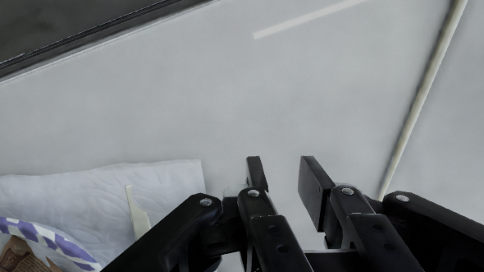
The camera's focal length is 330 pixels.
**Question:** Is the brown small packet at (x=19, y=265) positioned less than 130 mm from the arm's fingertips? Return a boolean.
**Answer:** false

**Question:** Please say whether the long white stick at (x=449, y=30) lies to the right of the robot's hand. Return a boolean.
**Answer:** true

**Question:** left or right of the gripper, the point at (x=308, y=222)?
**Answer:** right

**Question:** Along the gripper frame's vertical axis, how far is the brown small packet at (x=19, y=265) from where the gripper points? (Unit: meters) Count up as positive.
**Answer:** -0.098

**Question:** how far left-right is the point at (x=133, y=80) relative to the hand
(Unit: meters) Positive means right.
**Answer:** -0.081

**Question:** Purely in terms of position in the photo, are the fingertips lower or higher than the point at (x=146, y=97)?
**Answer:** lower

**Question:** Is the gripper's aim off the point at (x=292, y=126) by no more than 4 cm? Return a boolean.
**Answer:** true

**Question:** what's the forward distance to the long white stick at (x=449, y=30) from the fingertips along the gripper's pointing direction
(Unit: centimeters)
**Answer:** 3.7

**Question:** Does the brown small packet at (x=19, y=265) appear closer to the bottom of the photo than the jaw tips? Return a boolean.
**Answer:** true

